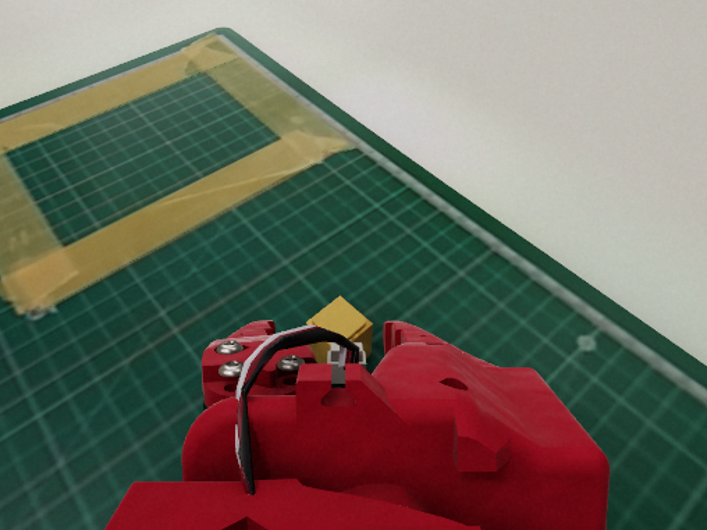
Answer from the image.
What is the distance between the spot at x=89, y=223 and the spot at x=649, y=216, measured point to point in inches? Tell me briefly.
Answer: Roughly 9.7 in.
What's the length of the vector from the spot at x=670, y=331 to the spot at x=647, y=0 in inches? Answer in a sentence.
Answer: The distance is about 11.4 in.
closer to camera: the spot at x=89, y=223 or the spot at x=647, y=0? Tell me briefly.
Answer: The spot at x=89, y=223, by the look of it.
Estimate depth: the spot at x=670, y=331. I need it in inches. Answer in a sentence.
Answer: I'd estimate 8.5 in.
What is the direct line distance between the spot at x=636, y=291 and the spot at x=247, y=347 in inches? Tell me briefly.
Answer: ~7.0 in
